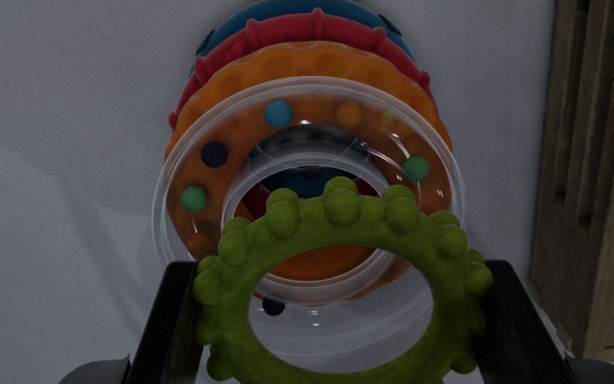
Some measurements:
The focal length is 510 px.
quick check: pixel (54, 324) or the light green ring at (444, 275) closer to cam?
the light green ring at (444, 275)

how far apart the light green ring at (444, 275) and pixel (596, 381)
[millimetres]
approximately 32 mm

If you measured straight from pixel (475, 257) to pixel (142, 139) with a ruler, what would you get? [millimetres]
approximately 159 mm

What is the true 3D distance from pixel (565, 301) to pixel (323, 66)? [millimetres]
approximately 166 mm

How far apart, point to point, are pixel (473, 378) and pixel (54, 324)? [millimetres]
approximately 237 mm

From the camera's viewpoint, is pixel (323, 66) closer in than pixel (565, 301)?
yes

